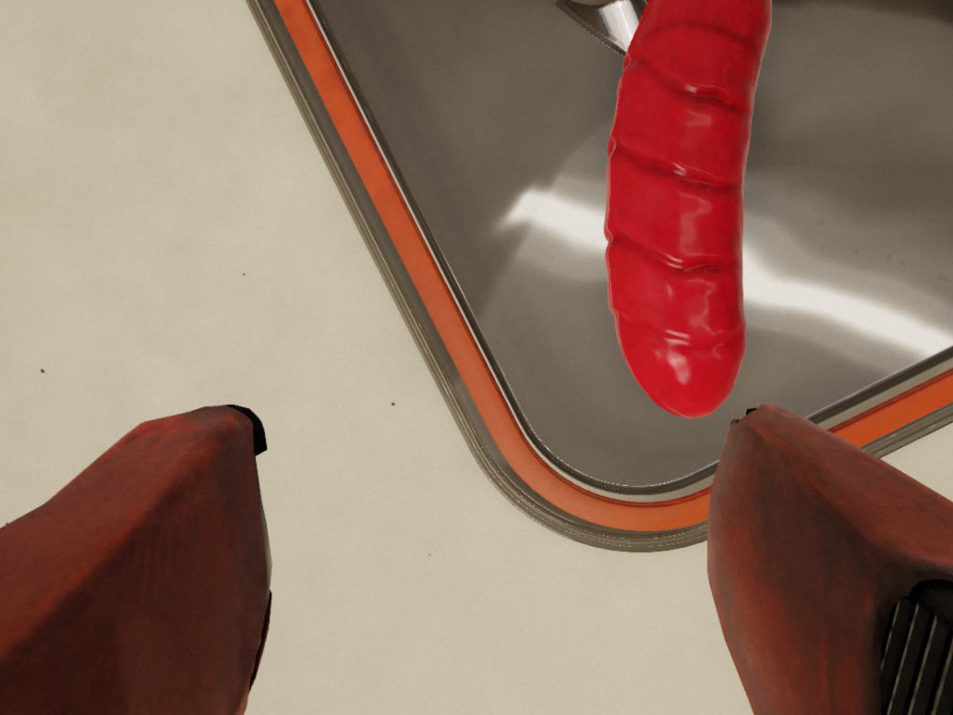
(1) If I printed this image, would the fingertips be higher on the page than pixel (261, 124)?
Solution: No.
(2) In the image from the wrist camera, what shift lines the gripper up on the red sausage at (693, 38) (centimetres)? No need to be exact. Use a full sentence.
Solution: The lateral and vertical move bringing the gripper in line with the red sausage is 4 centimetres right and 4 centimetres up.
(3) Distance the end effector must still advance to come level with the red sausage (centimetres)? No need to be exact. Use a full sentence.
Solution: The along-axis distance from the fingertips to the red sausage works out to 10 centimetres.
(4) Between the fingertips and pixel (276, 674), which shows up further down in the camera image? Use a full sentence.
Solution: Pixel (276, 674) is further down in the camera image.
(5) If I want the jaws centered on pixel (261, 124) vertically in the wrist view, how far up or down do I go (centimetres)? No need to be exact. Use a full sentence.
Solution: In the tool frame, the up-or-down offset from the tool line to pixel (261, 124) is 2 centimetres up.
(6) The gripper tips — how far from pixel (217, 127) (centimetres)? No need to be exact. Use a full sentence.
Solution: Pixel (217, 127) is located 14 centimetres from the end effector's fingertips.
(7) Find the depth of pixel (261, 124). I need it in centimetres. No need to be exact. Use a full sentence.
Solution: The distance from the camera to pixel (261, 124) is 20 centimetres.
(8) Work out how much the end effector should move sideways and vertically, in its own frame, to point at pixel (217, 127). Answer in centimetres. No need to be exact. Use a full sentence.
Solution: To center pixel (217, 127) on the tool axis, the gripper moves 6 centimetres left and 2 centimetres up.
